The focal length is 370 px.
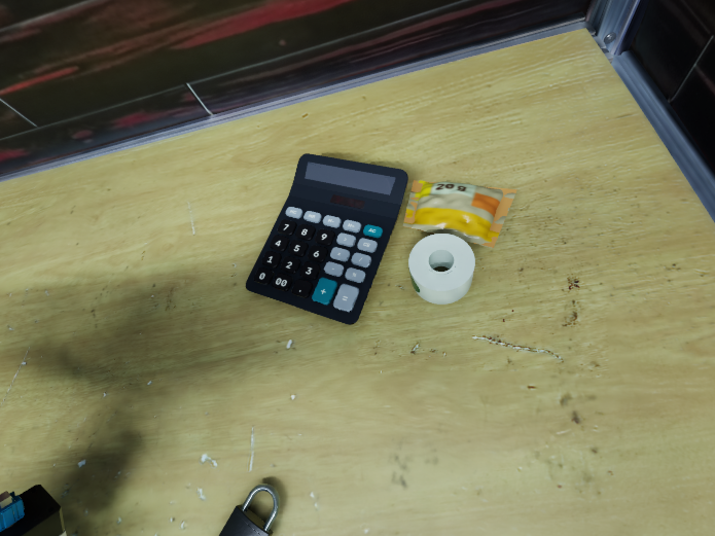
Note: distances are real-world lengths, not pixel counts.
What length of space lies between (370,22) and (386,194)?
227 mm

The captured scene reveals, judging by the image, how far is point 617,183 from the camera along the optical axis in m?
0.33

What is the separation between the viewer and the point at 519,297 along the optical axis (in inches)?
11.82

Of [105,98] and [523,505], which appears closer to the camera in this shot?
[523,505]

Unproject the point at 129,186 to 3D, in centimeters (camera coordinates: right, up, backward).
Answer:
(-29.1, 10.3, -46.1)

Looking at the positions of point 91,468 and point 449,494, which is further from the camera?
point 91,468

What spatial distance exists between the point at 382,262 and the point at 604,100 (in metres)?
0.27

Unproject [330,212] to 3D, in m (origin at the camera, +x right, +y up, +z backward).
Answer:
(-0.027, 0.054, -0.359)

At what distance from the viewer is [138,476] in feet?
0.98

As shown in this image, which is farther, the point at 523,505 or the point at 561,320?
the point at 561,320

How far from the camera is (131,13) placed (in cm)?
38.1

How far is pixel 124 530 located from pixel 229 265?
0.769 feet

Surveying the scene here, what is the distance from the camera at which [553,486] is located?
24.1 cm

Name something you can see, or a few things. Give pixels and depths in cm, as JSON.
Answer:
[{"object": "black calculator", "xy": [334, 226], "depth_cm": 34.9}, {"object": "black padlock", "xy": [248, 534], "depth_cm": 25.3}, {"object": "snack packet", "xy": [455, 204], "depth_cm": 33.2}, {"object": "white tape roll", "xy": [434, 255], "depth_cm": 30.7}]

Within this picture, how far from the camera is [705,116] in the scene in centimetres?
35.8

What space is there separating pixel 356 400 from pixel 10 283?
0.44m

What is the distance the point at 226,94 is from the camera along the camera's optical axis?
0.48 meters

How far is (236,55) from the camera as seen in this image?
43.6cm
